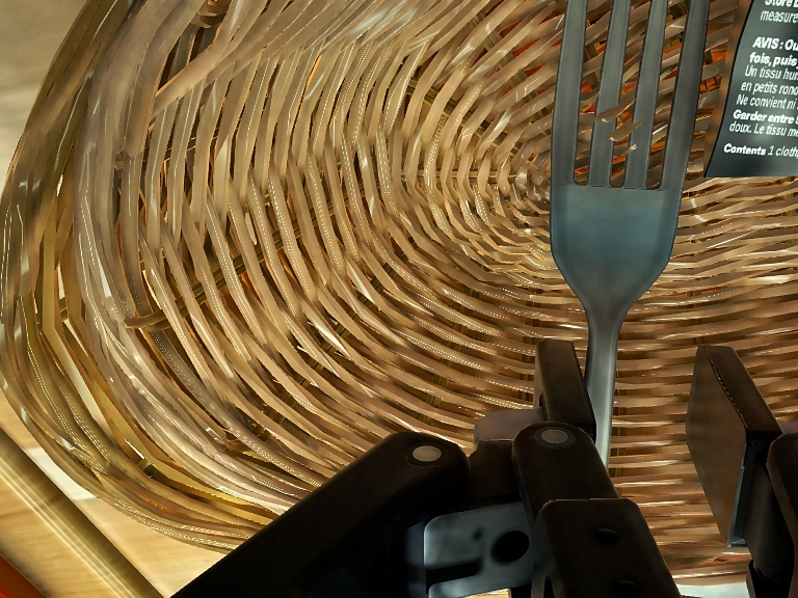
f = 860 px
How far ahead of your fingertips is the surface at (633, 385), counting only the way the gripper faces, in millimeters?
19 millimeters.
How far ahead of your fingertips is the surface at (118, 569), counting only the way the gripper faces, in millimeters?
102 millimeters.
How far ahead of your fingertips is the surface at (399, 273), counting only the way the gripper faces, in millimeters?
19 millimeters.
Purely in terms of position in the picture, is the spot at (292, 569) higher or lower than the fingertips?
In the picture, the spot at (292, 569) appears lower than the fingertips.
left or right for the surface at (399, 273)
Should be left.
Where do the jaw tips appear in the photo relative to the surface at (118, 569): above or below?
The jaw tips appear above the surface at (118, 569) in the photo.
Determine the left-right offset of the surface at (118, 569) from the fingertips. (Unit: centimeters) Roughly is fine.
Maybe 16 centimeters left.
